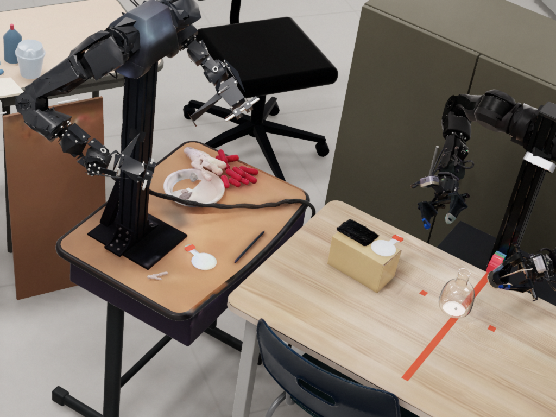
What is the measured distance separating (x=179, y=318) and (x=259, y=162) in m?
1.88

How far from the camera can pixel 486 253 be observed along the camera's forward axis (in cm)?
378.9

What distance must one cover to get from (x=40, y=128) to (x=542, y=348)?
147.1cm

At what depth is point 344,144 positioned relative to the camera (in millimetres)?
4255

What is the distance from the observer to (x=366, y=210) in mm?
4350

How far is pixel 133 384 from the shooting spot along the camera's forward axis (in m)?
3.83

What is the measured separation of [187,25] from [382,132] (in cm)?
134.3

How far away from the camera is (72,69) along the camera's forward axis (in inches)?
108.13

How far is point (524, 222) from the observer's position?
3.30 meters

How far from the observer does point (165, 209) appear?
11.168 ft

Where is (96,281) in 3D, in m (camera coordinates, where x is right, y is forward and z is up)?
(-0.514, 3.253, -0.207)

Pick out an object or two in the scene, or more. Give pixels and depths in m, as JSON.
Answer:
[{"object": "clear round container", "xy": [453, 296], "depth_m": 3.150}, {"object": "white round paddle", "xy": [381, 248], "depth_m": 3.232}, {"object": "black fur cloth", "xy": [363, 238], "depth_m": 3.247}, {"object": "brown cardboard box", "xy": [363, 259], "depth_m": 3.214}]

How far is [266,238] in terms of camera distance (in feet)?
11.01

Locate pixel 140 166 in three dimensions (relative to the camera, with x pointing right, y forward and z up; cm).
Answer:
(-33.5, 280.3, 10.3)

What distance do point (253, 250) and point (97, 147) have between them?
2.284 feet

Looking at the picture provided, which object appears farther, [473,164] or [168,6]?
[473,164]

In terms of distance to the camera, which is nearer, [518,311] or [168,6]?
[168,6]

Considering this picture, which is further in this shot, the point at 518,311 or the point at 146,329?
the point at 146,329
